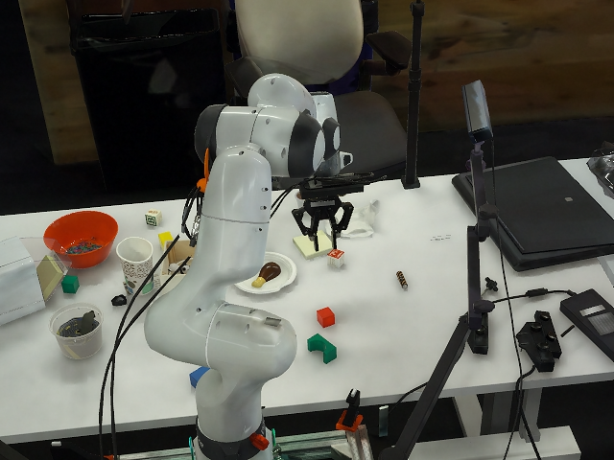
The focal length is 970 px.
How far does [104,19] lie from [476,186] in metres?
2.276

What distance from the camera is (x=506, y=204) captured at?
2413mm

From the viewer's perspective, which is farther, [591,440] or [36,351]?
[591,440]

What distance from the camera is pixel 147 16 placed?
370.0 centimetres

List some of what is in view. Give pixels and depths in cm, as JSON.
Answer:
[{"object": "plastic tub", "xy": [90, 340], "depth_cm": 204.4}, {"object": "black bin", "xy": [161, 74], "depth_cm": 361.9}, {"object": "black power adapter", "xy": [576, 310], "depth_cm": 210.4}]

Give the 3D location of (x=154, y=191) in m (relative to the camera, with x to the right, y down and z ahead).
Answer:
(-0.616, -0.157, 3.943)

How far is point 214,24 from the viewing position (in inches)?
142.11

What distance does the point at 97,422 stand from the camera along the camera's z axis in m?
1.924

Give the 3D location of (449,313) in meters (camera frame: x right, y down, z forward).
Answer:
(0.314, 0.185, 2.147)

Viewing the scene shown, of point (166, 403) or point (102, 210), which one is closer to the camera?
point (166, 403)

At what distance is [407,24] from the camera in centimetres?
391.6

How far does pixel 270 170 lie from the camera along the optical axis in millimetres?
1534

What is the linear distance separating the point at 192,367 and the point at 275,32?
1583 millimetres

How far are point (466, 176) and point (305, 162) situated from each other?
3.402 feet

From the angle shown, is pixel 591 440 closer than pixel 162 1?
Yes

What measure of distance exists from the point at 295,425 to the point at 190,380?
99.5 cm

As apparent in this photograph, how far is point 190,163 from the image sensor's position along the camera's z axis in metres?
3.903

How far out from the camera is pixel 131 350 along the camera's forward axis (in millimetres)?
2085
